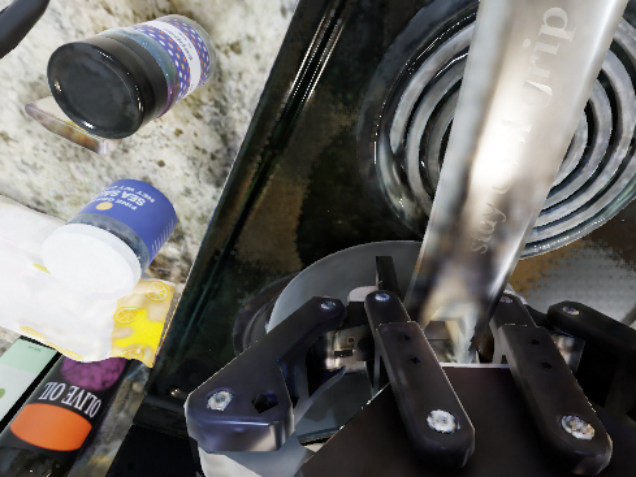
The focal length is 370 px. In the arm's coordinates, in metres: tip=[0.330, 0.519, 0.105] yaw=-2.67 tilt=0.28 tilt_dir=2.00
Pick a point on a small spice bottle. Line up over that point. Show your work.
Small spice bottle: pixel (172, 43)
Spot straight below the gripper: (401, 169)
Error right in the image ≈ -0.134 m
Error up in the image ≈ 0.082 m
Image right, in the arm's axes = (cos(yaw), sin(yaw)) = (cos(-2.67), sin(-2.67)) = (-0.891, -0.454)
Image up, in the arm's axes = (-sin(yaw), cos(yaw)) = (0.454, -0.891)
Move = error right · image right + error up · image up = -0.134 · (-0.891, -0.454) + 0.082 · (0.454, -0.891) = (0.157, -0.012) m
Goal = tip + move = (0.330, 0.519) + (0.157, -0.012) = (0.487, 0.507) m
Length of the move = √(0.157² + (-0.012)²) = 0.157 m
Lined up to begin with (within 0.02 m)? 0.157 ≥ 0.02, so no
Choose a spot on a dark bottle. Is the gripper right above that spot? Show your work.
Dark bottle: pixel (57, 434)
Spot straight below the gripper: (401, 169)
Error right in the image ≈ -0.308 m
Error up in the image ≈ -0.239 m
Image right, in the arm's axes = (cos(yaw), sin(yaw)) = (cos(-2.67), sin(-2.67)) = (-0.891, -0.454)
Image up, in the arm's axes = (-sin(yaw), cos(yaw)) = (0.454, -0.891)
Move = error right · image right + error up · image up = -0.308 · (-0.891, -0.454) + (-0.239) · (0.454, -0.891) = (0.166, 0.353) m
Goal = tip + move = (0.330, 0.519) + (0.166, 0.353) = (0.496, 0.872) m
Length of the move = √(0.166² + 0.353²) = 0.390 m
Lined up (within 0.02 m)? 0.390 ≥ 0.02, so no
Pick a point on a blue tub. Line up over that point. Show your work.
Blue tub: pixel (150, 229)
Spot straight below the gripper: (401, 169)
Error right in the image ≈ -0.195 m
Error up in the image ≈ -0.052 m
Image right, in the arm's axes = (cos(yaw), sin(yaw)) = (cos(-2.67), sin(-2.67)) = (-0.891, -0.454)
Image up, in the arm's axes = (-sin(yaw), cos(yaw)) = (0.454, -0.891)
Move = error right · image right + error up · image up = -0.195 · (-0.891, -0.454) + (-0.052) · (0.454, -0.891) = (0.150, 0.135) m
Goal = tip + move = (0.330, 0.519) + (0.150, 0.135) = (0.480, 0.654) m
Length of the move = √(0.150² + 0.135²) = 0.202 m
Lined up to begin with (within 0.02 m)? 0.202 ≥ 0.02, so no
